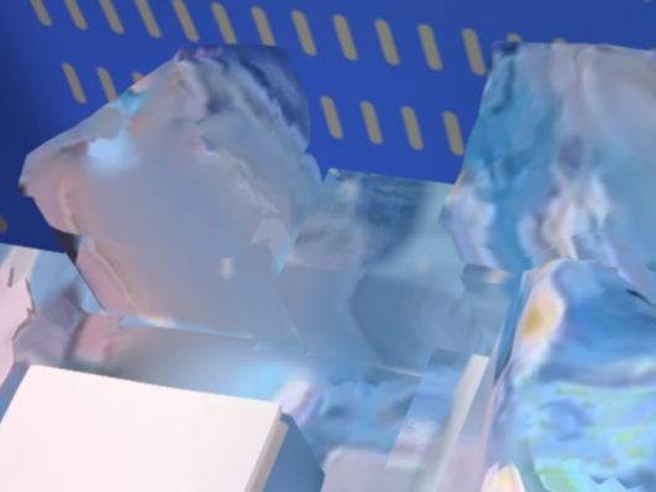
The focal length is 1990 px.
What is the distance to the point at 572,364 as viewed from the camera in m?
0.818

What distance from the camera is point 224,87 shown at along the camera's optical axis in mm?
994

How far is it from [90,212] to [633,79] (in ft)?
0.971

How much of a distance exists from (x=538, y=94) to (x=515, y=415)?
153 millimetres

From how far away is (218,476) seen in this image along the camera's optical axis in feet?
2.968

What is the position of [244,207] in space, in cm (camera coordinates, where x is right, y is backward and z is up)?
(-4.1, -97.9, 1.9)

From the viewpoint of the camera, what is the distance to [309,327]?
39.60 inches

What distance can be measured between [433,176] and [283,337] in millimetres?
115

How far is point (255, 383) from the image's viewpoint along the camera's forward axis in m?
1.014

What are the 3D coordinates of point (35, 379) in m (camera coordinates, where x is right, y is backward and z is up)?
(-0.143, -0.973, -0.065)

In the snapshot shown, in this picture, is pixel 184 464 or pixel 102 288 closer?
pixel 184 464

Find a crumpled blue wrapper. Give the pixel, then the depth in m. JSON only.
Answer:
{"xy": [228, 159], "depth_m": 0.978}

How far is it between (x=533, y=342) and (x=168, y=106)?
0.852 ft

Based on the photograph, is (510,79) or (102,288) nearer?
(510,79)

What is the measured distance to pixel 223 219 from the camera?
0.968 m

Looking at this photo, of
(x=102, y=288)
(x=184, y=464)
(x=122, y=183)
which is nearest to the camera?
(x=184, y=464)

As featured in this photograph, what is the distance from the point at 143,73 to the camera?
3.477ft

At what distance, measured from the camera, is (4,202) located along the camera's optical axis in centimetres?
113.6
